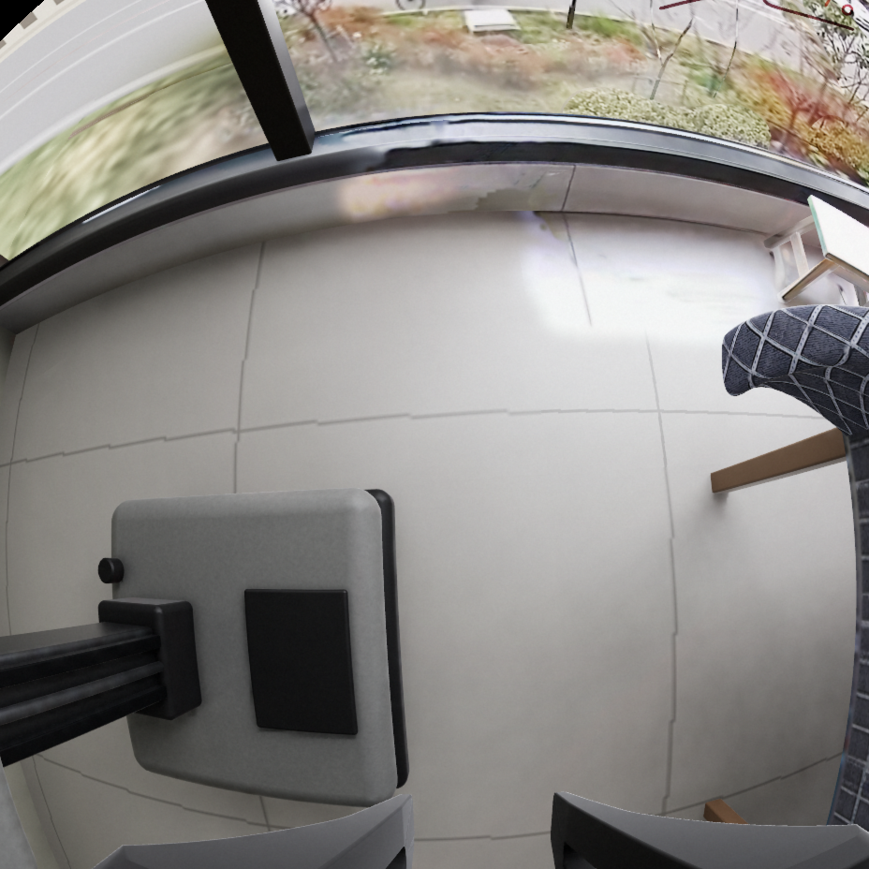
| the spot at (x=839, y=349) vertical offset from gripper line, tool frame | up: 233 millimeters |
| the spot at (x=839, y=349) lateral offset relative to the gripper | right: 330 millimeters |
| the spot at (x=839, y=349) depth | 295 millimeters |
